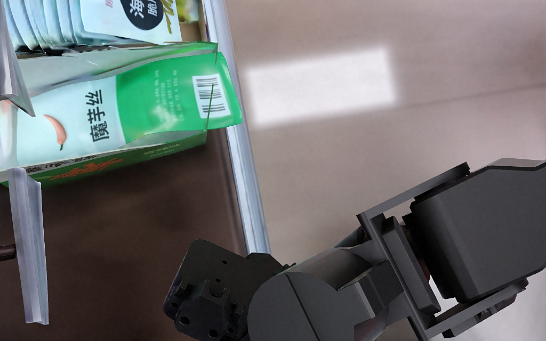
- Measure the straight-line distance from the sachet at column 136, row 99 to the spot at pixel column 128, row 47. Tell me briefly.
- I get 4.3 cm.
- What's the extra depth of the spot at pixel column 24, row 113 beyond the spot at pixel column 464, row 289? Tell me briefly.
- Close to 20.3 cm.
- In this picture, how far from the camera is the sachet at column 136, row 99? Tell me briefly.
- 64.1 cm or so.
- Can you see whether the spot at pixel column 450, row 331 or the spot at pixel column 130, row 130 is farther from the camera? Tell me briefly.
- The spot at pixel column 130, row 130 lies farther out.
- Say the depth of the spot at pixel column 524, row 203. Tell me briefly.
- Its depth is about 42.8 cm.
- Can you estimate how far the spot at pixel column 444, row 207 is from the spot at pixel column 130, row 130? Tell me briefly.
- Somewhere around 28.5 cm.
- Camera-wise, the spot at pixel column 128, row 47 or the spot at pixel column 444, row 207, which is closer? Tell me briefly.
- Closer: the spot at pixel column 444, row 207
